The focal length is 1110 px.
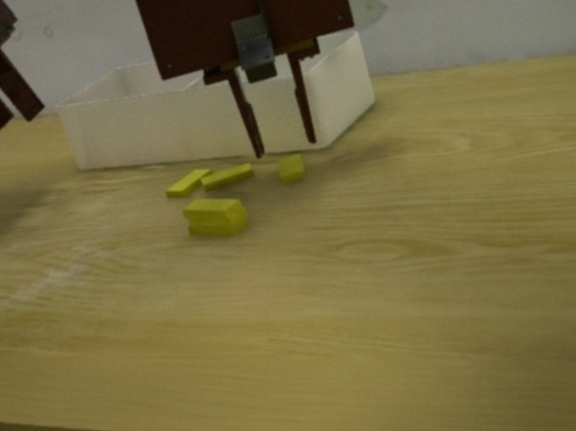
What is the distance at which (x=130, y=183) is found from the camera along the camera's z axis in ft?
3.441

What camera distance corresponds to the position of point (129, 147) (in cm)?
108.9

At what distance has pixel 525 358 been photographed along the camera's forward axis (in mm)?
584

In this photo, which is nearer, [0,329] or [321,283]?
[321,283]

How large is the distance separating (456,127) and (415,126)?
1.76 inches

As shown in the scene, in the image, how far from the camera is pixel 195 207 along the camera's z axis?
0.869m

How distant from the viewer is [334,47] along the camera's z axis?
1.068 meters

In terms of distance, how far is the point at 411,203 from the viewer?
0.817 m

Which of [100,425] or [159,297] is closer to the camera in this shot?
[100,425]

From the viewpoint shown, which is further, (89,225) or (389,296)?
(89,225)

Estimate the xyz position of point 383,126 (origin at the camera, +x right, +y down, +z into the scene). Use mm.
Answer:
(86, -80, 998)

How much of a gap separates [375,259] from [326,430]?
0.642 ft

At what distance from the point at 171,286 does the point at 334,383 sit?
219mm

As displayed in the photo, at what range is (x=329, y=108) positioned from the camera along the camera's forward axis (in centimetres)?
99.0

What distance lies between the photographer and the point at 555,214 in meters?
0.734

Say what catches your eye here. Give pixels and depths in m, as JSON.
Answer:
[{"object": "yellow block", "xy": [291, 170], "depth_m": 0.935}]

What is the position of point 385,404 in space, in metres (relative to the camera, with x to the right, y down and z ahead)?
(0.051, 0.099, 0.580)

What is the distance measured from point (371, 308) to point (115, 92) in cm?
59.3
